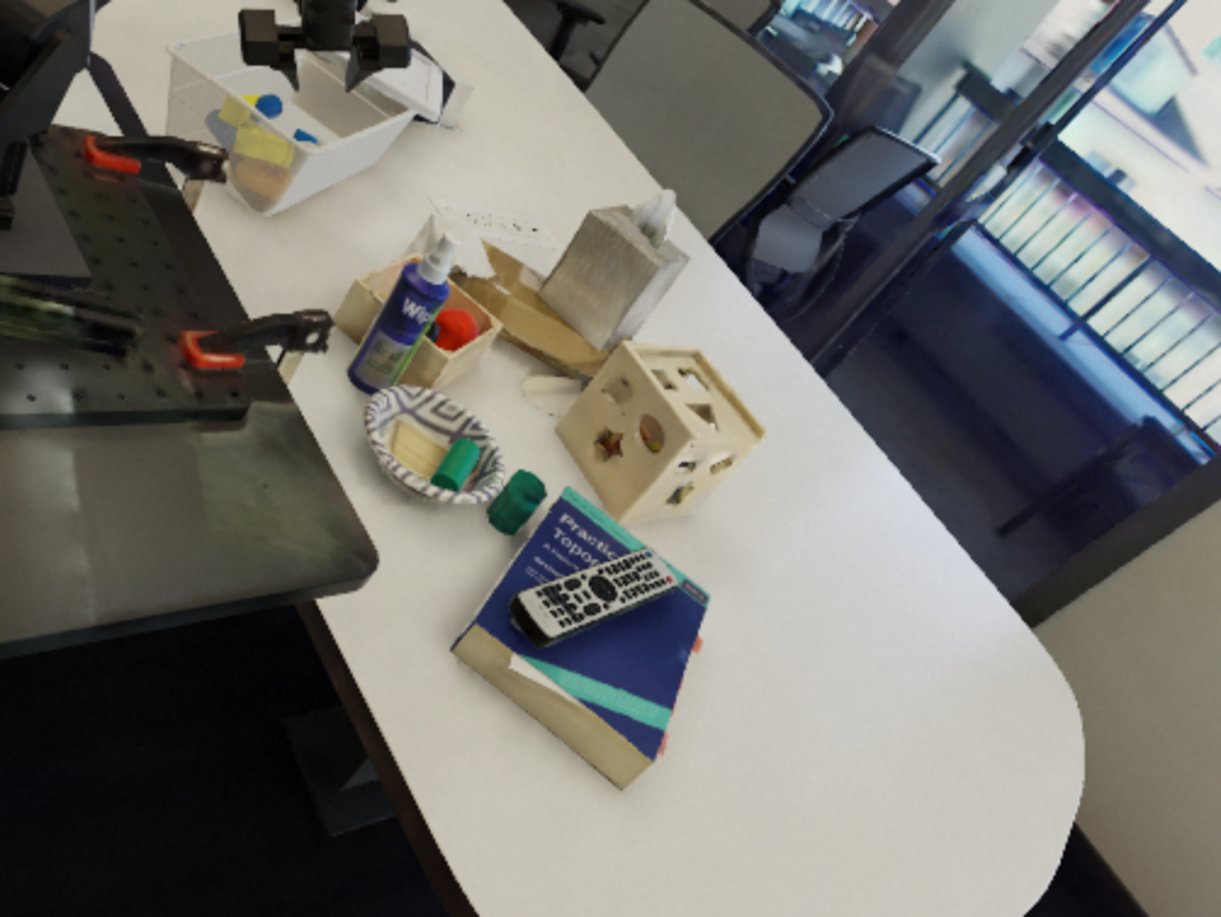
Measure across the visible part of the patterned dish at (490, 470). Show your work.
Actual span: about 14.9 cm
Edges: (366, 403), (498, 491)
Apparent span = sqrt((498 - 366)^2 + (491 - 403)^2) = 159 px
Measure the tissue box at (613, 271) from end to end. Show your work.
Actual span: about 13.8 cm
Edges: (572, 328), (641, 233)
Apparent span = sqrt((641 - 572)^2 + (328 - 233)^2) = 117 px
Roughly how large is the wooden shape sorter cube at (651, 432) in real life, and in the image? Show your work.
Actual span: about 20.4 cm
Edges: (593, 491), (717, 367)
Apparent span = sqrt((717 - 593)^2 + (491 - 367)^2) = 175 px
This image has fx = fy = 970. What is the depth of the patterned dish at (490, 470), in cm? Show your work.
Distance from the camera = focal length * actual span / apparent span = 970 * 14.9 / 159 = 90.9 cm
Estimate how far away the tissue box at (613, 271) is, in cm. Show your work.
Distance from the camera = focal length * actual span / apparent span = 970 * 13.8 / 117 = 114.4 cm
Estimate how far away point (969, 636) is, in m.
1.294
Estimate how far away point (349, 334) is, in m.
1.034
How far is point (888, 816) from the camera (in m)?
0.949
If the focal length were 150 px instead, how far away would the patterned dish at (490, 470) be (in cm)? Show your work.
Distance from the camera = focal length * actual span / apparent span = 150 * 14.9 / 159 = 14.1 cm
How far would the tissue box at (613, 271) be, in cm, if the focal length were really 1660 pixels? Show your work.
Distance from the camera = focal length * actual span / apparent span = 1660 * 13.8 / 117 = 195.8 cm
